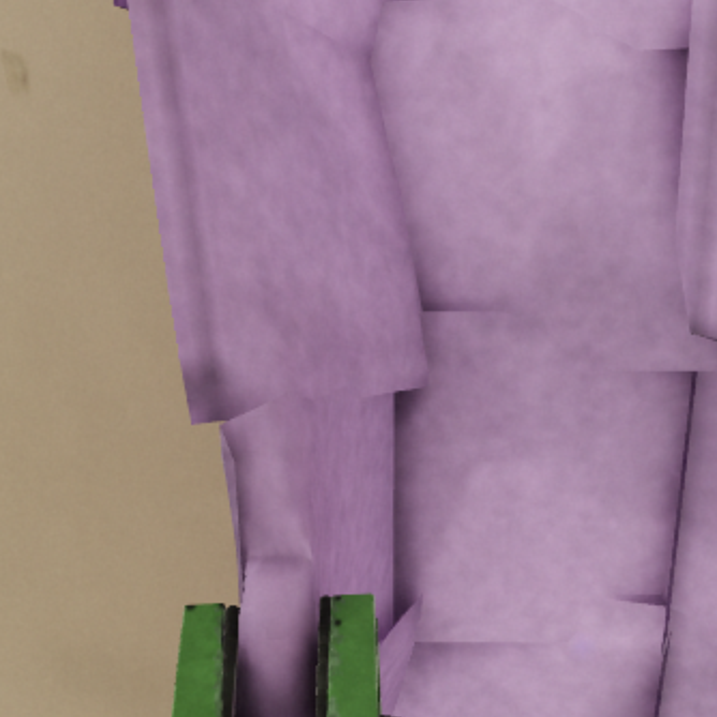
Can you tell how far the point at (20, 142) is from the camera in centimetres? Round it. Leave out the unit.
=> 31
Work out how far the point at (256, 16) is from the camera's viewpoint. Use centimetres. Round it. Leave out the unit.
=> 18
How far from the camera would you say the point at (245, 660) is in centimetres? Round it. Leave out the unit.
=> 14
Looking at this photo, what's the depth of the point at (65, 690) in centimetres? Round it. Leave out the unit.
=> 40
